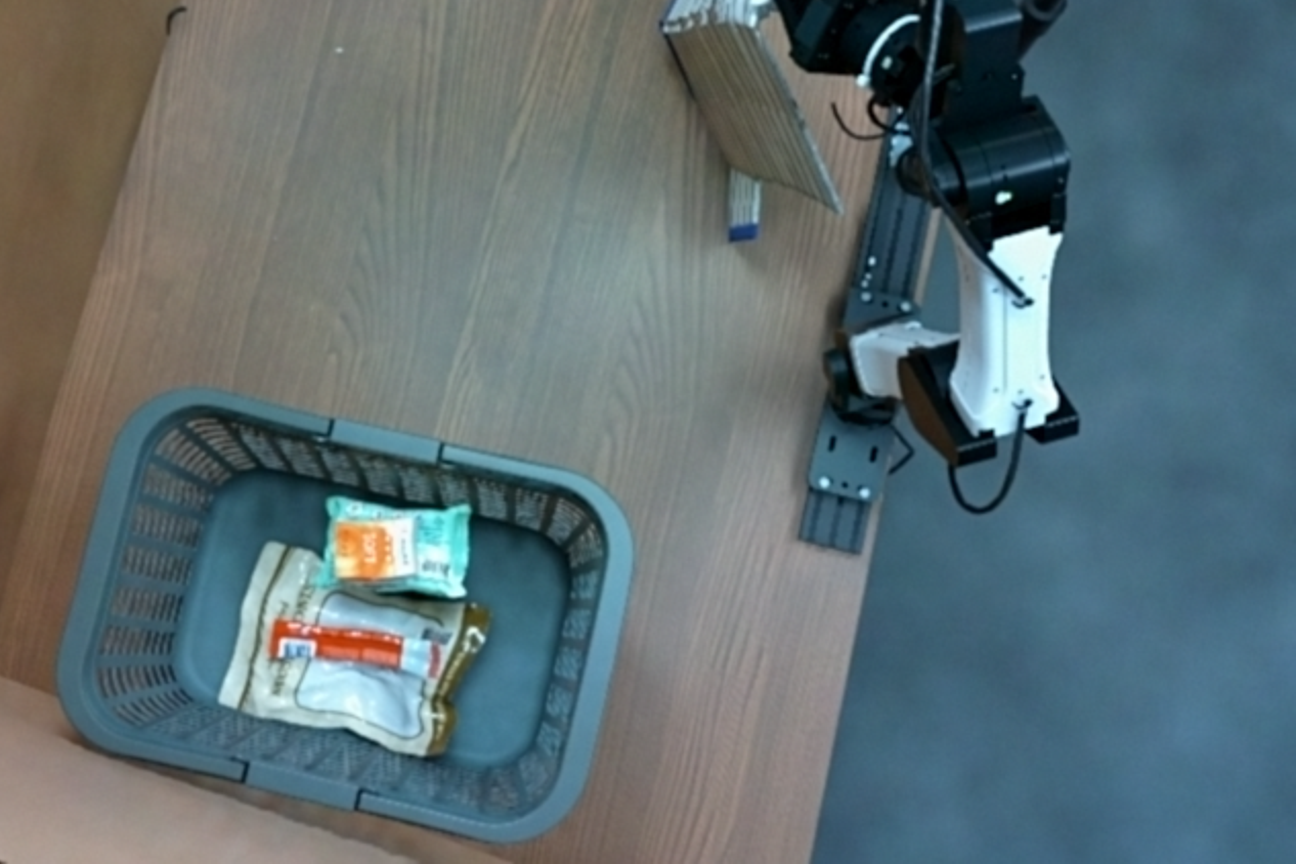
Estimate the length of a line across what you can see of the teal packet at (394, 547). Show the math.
Real span ≈ 12.4 cm
Opposite edges: (327, 543), (466, 552)
Span in pixels = √((466 − 327)² + (552 − 543)²) = 139 px
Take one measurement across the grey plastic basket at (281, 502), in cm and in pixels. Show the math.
Real span ≈ 43.5 cm
Opposite edges: (84, 553), (611, 675)
Span in pixels = √((611 − 84)² + (675 − 553)²) = 541 px
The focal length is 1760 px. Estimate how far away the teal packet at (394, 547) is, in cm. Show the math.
Distance = focal length × real span ÷ span in pixels = 1760 × 12.4 ÷ 139 = 157.0 cm
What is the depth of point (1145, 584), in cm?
239.3
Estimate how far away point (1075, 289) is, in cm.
248.0
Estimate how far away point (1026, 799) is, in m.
2.338
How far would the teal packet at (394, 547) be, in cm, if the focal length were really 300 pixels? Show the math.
Distance = focal length × real span ÷ span in pixels = 300 × 12.4 ÷ 139 = 26.8 cm
